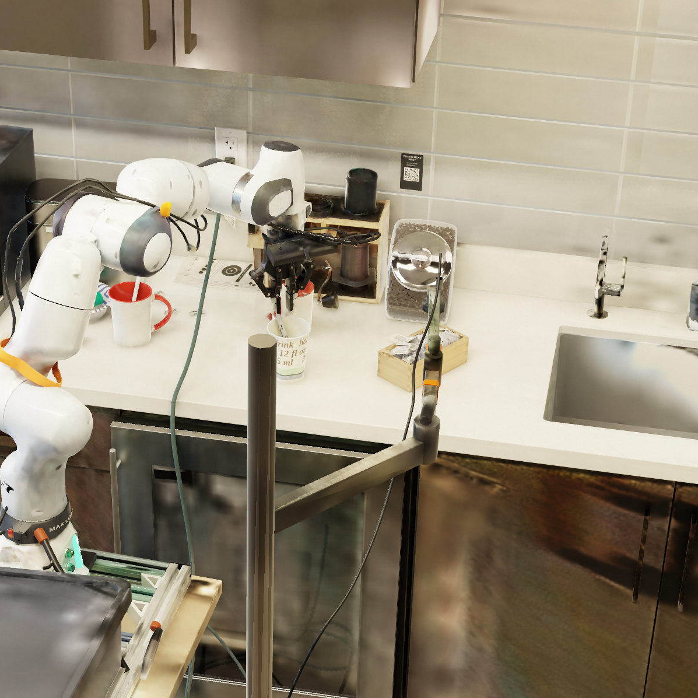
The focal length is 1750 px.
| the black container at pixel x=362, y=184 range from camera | 3.71 m |
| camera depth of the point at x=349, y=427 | 3.41 m |
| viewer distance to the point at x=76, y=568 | 3.10 m |
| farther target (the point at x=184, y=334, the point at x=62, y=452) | The point at x=184, y=334 |
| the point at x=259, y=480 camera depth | 2.38 m |
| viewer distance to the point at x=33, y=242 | 3.77 m |
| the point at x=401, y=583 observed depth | 3.56 m |
